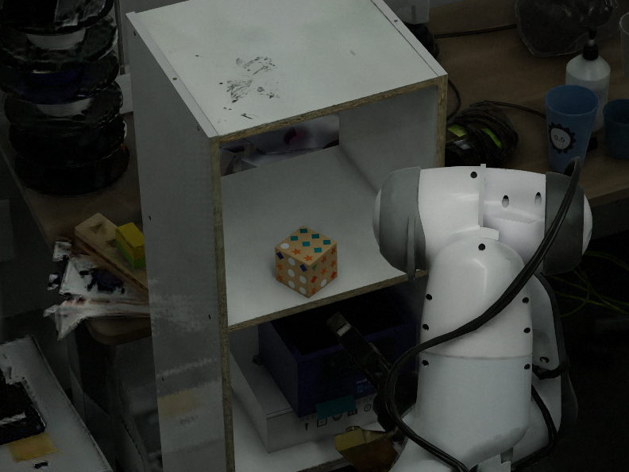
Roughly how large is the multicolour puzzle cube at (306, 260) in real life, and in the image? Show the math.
Actual size ≈ 7.9 cm
Endpoints: (291, 288), (321, 234)
Size in pixels = √((321 − 291)² + (288 − 234)²) = 62 px
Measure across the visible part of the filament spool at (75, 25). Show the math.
Actual size ≈ 19.2 cm
Endpoints: (9, 64), (113, 4)
Size in pixels = √((113 − 9)² + (64 − 4)²) = 120 px
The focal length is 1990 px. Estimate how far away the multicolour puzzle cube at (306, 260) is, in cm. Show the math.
Distance from the camera = focal length × actual size / size in pixels = 1990 × 7.9 / 62 = 253.6 cm
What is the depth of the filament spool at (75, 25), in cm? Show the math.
Distance from the camera = focal length × actual size / size in pixels = 1990 × 19.2 / 120 = 318.4 cm
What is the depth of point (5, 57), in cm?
319.2
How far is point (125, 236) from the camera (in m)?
3.12
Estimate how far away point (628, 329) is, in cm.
394.3
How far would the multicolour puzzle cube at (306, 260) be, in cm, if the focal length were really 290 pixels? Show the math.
Distance from the camera = focal length × actual size / size in pixels = 290 × 7.9 / 62 = 37.0 cm
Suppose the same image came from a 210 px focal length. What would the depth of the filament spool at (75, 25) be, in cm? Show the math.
Distance from the camera = focal length × actual size / size in pixels = 210 × 19.2 / 120 = 33.6 cm
